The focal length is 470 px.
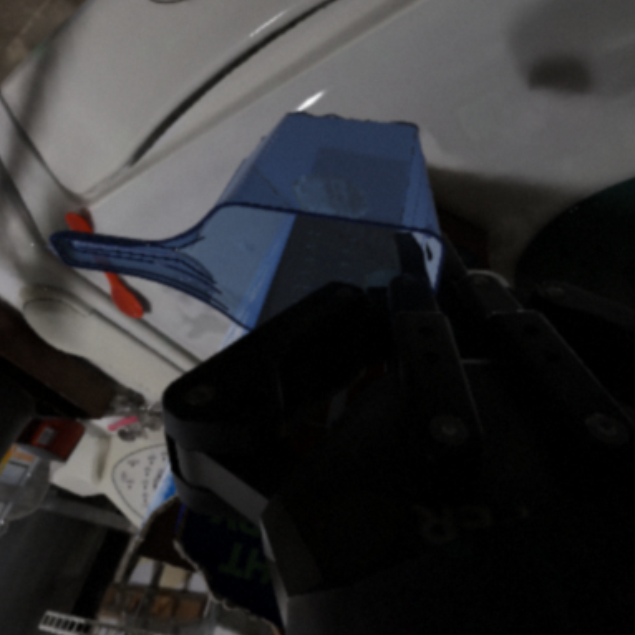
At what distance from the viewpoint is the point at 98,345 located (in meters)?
0.666

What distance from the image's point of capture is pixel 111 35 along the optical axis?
36.4 cm

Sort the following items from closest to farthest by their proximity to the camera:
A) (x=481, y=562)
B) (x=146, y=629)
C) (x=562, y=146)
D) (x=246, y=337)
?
(x=481, y=562) → (x=246, y=337) → (x=562, y=146) → (x=146, y=629)

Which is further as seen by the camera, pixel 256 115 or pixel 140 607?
pixel 140 607

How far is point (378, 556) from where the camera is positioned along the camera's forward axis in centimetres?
6.7

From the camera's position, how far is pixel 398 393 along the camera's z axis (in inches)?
3.72

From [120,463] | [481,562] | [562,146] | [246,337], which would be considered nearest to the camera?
[481,562]

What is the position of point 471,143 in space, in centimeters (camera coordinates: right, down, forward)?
(11.0, -12.5, 30.9)

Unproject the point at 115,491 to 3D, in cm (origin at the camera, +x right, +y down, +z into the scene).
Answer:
(-39.5, 33.1, 101.0)

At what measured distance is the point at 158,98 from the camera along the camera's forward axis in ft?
1.196

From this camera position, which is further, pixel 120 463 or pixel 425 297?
pixel 120 463

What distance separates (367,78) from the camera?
11.47 inches

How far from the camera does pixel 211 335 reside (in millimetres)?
618

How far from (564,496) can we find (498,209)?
0.318 m

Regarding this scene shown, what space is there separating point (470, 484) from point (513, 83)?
278 mm

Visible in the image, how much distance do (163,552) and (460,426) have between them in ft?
1.437

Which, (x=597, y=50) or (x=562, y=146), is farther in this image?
(x=562, y=146)

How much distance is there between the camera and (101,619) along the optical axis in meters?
1.389

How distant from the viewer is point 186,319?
59.7cm

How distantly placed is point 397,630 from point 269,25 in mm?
339

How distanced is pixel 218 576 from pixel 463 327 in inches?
5.47

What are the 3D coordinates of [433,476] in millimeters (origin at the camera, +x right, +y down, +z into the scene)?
(18, 24, 75)

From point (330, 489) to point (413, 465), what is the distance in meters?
0.014
